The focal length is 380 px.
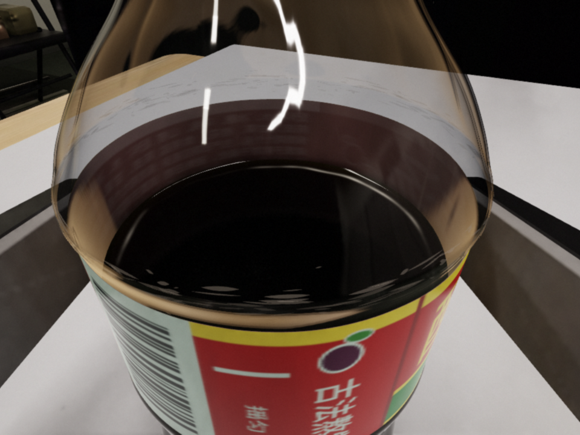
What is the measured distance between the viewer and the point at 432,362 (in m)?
0.14

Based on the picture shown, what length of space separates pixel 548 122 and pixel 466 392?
274mm

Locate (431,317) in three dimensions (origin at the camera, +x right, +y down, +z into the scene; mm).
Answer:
(18, 12, 48)

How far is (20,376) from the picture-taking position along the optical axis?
13.6 cm

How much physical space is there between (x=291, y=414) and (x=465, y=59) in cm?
142.4

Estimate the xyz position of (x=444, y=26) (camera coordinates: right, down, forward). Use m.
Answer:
(0.454, -0.558, 1.119)

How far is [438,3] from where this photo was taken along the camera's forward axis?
1.07m

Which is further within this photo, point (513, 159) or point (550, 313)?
point (513, 159)

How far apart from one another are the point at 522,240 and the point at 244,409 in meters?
0.05

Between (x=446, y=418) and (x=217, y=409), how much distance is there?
10.7 centimetres

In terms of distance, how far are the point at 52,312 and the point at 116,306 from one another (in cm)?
3.0

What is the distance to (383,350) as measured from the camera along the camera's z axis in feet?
0.15

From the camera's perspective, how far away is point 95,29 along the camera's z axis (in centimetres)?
116.5

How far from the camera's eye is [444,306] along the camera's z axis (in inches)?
2.00

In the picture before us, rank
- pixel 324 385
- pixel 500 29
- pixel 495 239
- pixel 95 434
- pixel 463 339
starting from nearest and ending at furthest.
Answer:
1. pixel 324 385
2. pixel 495 239
3. pixel 95 434
4. pixel 463 339
5. pixel 500 29

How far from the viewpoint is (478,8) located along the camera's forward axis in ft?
3.76

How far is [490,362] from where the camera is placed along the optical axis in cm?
14.2

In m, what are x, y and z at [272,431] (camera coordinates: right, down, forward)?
(-0.002, 0.029, 0.051)

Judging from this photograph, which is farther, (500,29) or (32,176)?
(500,29)

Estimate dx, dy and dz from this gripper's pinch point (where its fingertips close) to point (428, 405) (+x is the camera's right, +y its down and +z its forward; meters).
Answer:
(0.050, 0.064, 0.041)

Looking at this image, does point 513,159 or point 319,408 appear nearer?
point 319,408

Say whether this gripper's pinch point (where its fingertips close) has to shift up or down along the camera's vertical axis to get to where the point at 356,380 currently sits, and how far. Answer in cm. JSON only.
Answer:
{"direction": "down", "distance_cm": 2.0}

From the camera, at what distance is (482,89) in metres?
0.38

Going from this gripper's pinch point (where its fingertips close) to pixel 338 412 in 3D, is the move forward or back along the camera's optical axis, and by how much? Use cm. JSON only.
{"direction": "back", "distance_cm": 3.8}

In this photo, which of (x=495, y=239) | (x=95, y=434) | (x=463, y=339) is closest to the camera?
(x=495, y=239)

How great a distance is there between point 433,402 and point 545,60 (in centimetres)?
135.3

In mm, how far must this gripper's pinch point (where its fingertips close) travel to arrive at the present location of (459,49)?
1356
